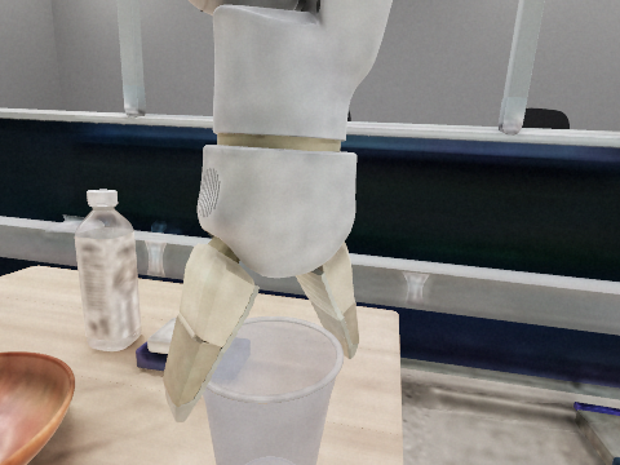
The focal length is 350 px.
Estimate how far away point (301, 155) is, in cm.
18.2
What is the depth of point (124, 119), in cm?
117.7
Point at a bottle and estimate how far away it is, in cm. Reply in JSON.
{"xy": [106, 311], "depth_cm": 46.6}
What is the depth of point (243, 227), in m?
0.179
